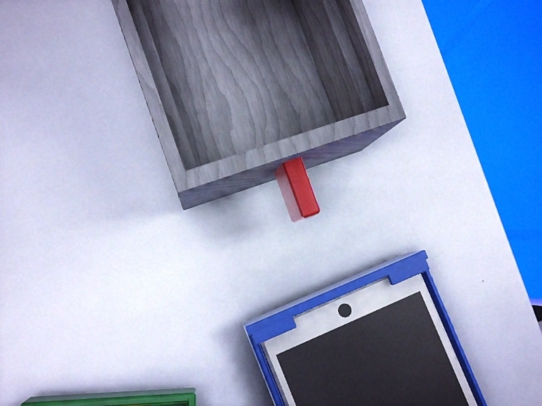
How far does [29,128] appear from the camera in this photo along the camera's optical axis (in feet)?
0.585

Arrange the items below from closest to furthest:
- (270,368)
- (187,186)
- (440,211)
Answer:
(187,186) → (270,368) → (440,211)

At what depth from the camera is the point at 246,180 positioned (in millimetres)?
162

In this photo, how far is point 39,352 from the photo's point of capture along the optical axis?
16.9 centimetres

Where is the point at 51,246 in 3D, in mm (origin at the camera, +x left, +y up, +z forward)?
(72, -14, 174)

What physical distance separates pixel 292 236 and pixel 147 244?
4.9cm

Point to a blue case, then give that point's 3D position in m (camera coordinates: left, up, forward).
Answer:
[413,265], at (-0.047, -0.020, 0.173)

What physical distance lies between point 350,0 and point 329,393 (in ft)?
0.391

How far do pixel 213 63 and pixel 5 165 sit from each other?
7.7 cm

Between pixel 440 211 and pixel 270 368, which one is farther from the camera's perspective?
pixel 440 211

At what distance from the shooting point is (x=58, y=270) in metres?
0.173

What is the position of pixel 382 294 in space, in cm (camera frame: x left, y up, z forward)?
(-3.6, -3.0, 17.4)

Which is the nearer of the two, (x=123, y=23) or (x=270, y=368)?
(x=123, y=23)

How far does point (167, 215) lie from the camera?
7.09 inches

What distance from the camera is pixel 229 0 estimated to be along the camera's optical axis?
185 millimetres

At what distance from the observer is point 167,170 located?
0.182 metres

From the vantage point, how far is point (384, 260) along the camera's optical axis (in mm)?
187
